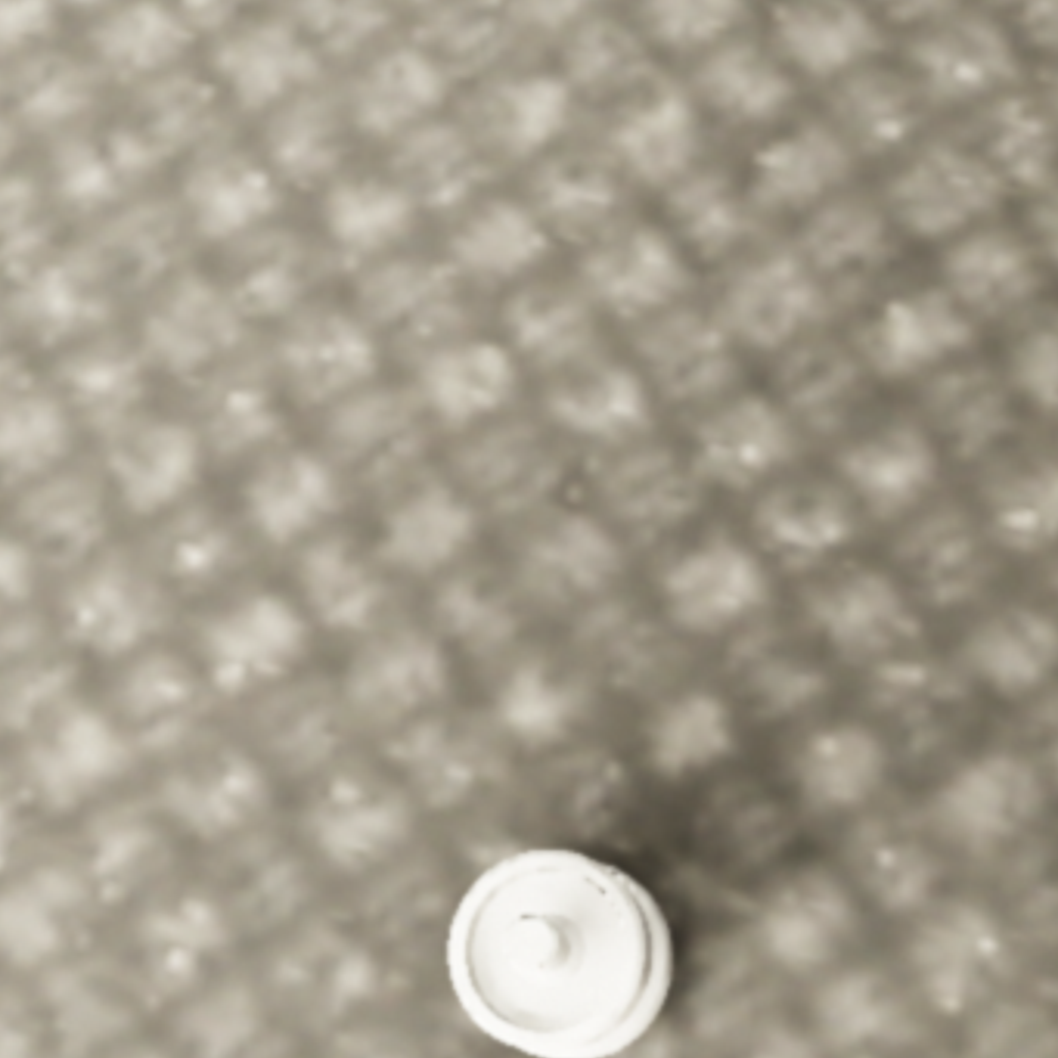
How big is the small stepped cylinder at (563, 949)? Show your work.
Actual size ≈ 1.3 cm
Edge pixels: (516, 1045), (605, 866)
Size in pixels = √((605 − 516)² + (1045 − 866)²) = 200 px
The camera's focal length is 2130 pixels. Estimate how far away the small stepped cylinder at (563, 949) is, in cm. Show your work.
Distance = focal length × actual size / size in pixels = 2130 × 1.3 / 200 = 13.8 cm
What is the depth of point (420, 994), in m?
0.160
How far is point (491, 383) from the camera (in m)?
0.172
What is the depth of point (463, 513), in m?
0.169
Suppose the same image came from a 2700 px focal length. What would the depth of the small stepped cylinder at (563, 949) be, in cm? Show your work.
Distance = focal length × actual size / size in pixels = 2700 × 1.3 / 200 = 17.6 cm
